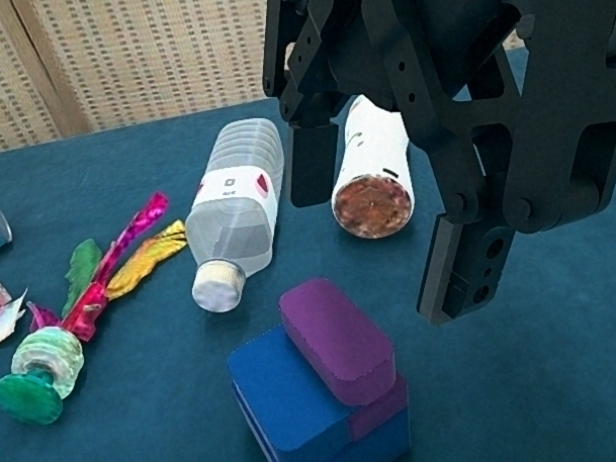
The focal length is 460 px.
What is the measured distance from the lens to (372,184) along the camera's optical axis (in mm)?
334

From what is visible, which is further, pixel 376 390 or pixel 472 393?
pixel 472 393

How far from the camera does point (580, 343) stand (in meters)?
0.264

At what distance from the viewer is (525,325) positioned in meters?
0.280

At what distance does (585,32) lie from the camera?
0.280 ft

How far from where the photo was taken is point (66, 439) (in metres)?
0.270

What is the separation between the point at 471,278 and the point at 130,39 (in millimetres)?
838

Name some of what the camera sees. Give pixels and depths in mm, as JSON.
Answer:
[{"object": "blue block", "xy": [275, 366], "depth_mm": 213}, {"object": "clear plastic bottle", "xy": [249, 191], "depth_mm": 348}, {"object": "purple block", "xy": [326, 332], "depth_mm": 201}, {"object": "colourful feather shuttlecock", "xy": [42, 377], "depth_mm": 279}]

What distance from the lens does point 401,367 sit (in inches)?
10.66

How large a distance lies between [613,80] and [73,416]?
0.316m

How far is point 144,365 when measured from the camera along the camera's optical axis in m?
0.305

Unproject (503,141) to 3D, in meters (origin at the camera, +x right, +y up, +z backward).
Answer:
(0.055, 0.025, -0.128)

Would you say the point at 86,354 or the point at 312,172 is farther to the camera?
the point at 86,354

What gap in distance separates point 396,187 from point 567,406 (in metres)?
0.172

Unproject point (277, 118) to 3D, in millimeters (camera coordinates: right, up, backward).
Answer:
(-40, 147, -602)

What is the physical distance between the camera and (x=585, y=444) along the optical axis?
219 mm

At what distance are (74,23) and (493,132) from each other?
2.772 feet

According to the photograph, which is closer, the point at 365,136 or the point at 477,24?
the point at 477,24
